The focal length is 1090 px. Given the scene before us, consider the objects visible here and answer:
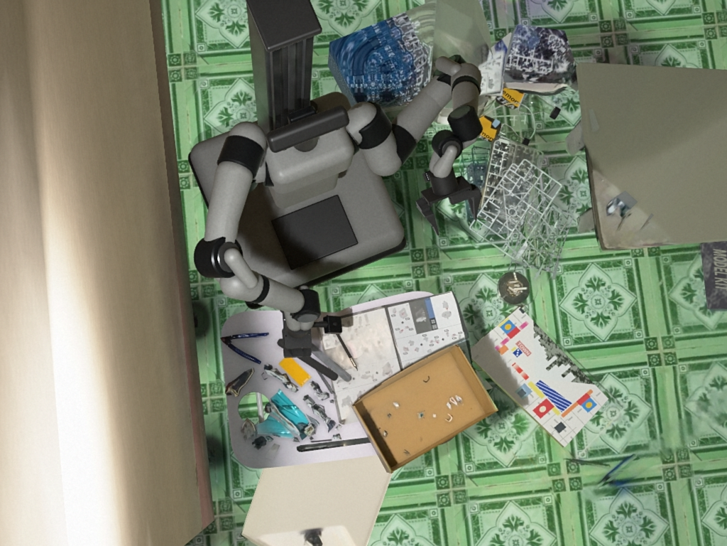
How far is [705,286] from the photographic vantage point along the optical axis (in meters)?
3.217

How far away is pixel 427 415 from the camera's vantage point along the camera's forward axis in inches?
109.79

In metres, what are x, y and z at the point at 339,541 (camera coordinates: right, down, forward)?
(-0.067, 0.736, 2.981)

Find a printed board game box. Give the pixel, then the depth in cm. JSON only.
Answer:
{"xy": [532, 370], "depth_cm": 307.6}

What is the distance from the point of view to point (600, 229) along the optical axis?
2909mm

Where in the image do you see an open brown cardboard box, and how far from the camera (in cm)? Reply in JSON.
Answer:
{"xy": [429, 397], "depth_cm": 279.6}

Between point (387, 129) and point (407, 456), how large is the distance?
84.8cm

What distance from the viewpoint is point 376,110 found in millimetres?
2457

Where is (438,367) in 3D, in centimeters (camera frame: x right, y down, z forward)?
(19.4, 24.5, 281.0)

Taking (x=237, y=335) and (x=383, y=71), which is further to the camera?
(x=383, y=71)

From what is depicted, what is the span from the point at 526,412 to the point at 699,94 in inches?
39.56

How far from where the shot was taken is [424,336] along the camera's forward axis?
2825 mm

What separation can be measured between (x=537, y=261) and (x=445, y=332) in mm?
504

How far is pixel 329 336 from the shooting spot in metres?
2.808

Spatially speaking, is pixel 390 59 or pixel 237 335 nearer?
pixel 237 335

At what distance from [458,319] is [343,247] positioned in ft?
1.239

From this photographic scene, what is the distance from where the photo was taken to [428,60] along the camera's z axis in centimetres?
309.3

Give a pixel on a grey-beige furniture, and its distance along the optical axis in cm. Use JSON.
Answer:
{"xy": [664, 119], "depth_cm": 296.7}

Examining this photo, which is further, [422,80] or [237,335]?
[422,80]

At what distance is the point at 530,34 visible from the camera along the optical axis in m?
3.177
